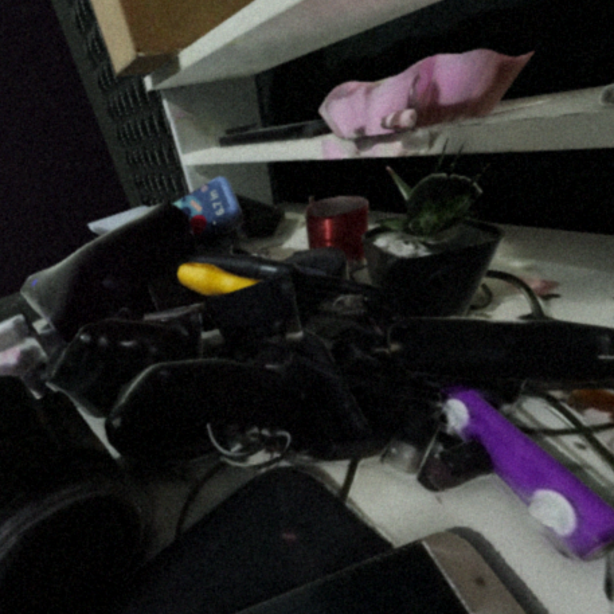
depth of the small potted plant located at 442,261

8.2in from the camera.

Camera-wise, the surface at 437,345 or the surface at 341,489, which is closer?

That would be the surface at 341,489.

Which is nearest the camera out of the surface at 11,577 and the surface at 284,223?

the surface at 11,577

The surface at 31,198 or the surface at 61,606: which one is farther away from the camera?

The farther one is the surface at 31,198.

What depth does the camera see the surface at 63,363 at?

It's about 6.9in away.

